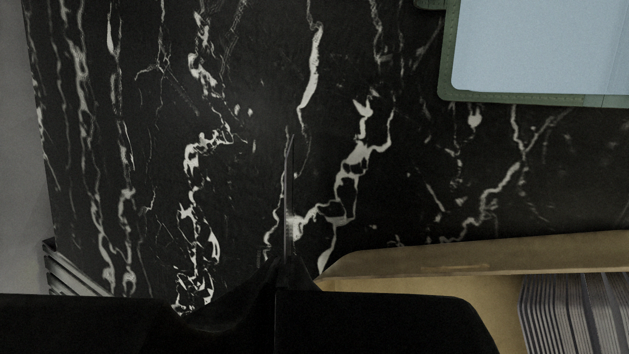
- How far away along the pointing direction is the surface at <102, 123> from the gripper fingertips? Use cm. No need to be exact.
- 19 centimeters.
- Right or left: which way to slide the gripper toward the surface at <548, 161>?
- Right.
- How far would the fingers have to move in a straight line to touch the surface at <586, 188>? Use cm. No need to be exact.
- 13 centimeters.
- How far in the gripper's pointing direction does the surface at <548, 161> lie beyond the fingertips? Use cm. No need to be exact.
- 4 centimeters.
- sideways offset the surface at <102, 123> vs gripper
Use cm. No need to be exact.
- Left 19 centimeters.
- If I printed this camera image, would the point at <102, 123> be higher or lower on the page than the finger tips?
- Higher.
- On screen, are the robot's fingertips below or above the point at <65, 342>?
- Above.
